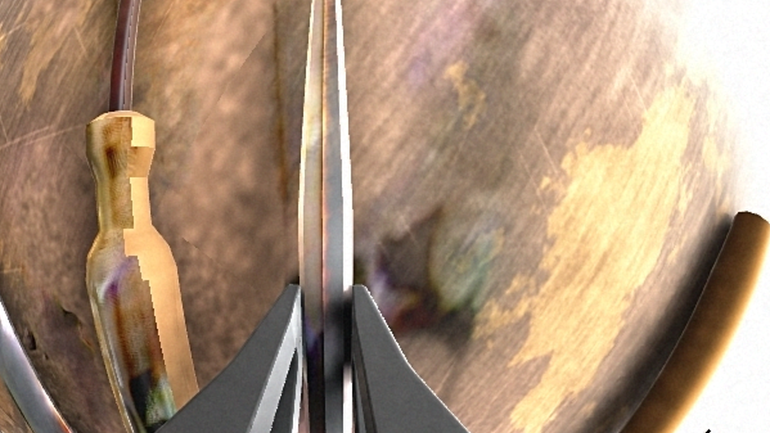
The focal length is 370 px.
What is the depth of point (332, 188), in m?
0.081
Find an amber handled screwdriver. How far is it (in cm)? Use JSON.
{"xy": [122, 141], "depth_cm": 8.0}
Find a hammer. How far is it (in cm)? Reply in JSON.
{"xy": [742, 249], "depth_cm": 8.7}
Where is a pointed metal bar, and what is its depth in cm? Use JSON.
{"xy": [322, 220], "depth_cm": 8.1}
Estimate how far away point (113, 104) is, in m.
0.083
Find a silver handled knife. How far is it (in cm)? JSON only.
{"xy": [45, 427], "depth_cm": 11.3}
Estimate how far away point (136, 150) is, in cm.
8.4
